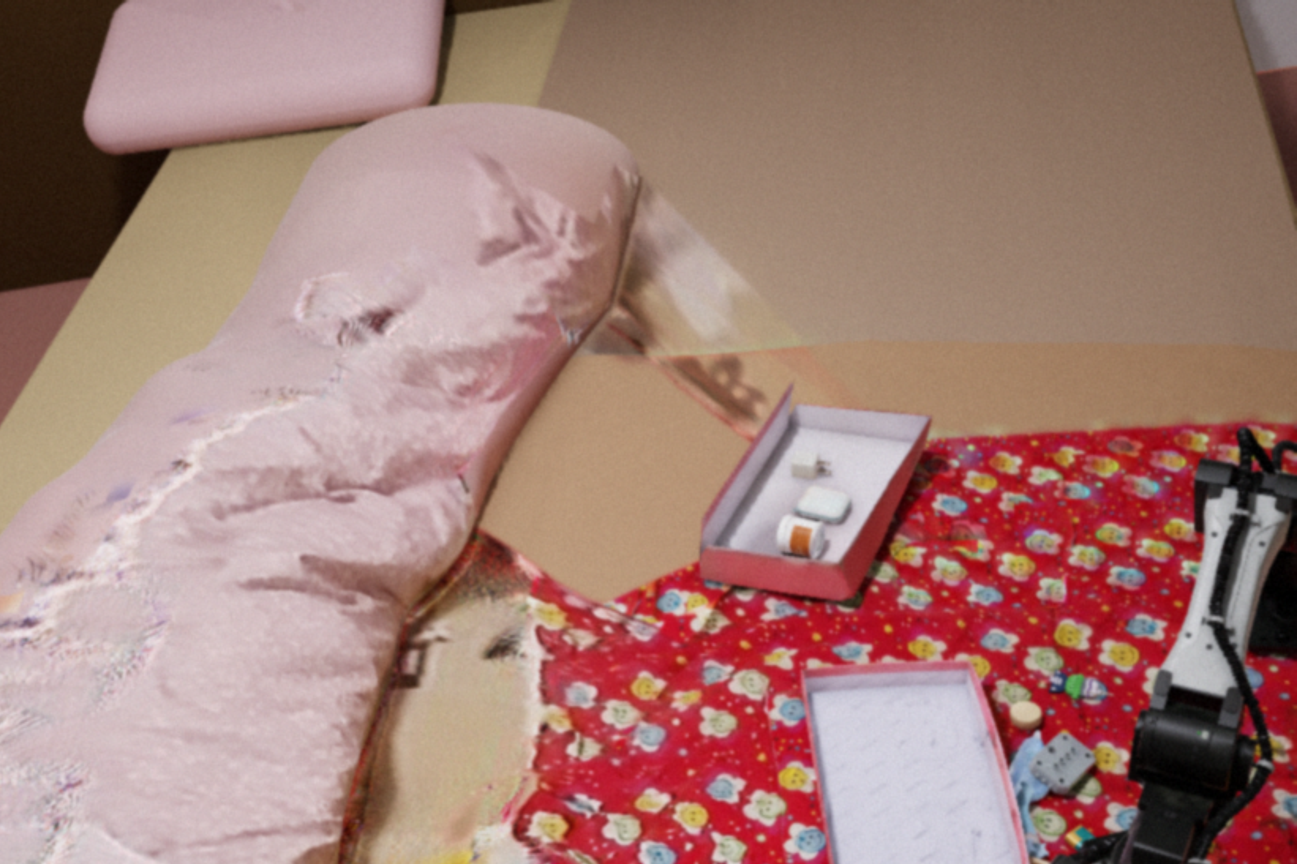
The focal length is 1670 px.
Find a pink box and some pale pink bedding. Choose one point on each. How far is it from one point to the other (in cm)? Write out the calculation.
Pink box: at (727, 540), depth: about 192.3 cm
Pale pink bedding: at (180, 687), depth: about 173.1 cm
Difference in the image plane: about 61.1 cm
Depth difference = 192.3 - 173.1 = 19.2 cm
Distance = sqrt(difference in the image plane^2 + depth difference^2) = sqrt(61.1^2 + 19.2^2) = 64.0 cm
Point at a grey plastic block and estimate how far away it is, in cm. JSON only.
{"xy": [1048, 762], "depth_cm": 161.3}
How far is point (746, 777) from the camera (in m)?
1.686
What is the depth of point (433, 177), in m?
2.402
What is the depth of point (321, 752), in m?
1.732
